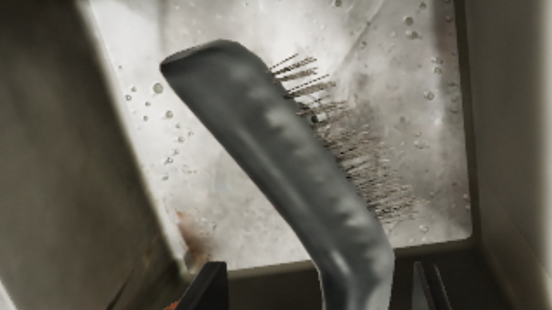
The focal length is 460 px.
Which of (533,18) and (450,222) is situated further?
(450,222)

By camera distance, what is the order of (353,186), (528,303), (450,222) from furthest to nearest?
(450,222) → (528,303) → (353,186)

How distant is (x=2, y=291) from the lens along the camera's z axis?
1.494 ft

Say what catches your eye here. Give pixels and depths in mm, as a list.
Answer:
- dark grey wire brush (215,89): 136 mm

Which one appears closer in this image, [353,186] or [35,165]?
[353,186]

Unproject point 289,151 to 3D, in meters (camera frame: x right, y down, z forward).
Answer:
(0.005, -0.001, 0.142)

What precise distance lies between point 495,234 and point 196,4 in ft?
1.62

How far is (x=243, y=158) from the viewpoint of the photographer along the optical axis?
0.479 ft

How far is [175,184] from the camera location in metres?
0.72

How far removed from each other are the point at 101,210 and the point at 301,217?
0.50 meters

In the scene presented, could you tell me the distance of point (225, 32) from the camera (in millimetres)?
629

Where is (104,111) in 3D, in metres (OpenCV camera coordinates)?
(-0.219, -0.056, 0.639)

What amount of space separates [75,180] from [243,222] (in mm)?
257

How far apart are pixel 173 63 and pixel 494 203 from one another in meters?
0.52

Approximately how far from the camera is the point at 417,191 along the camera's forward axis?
66.5cm

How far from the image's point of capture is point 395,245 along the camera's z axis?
27.07 inches

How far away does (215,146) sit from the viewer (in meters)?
0.69

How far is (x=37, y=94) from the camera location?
1.736 feet
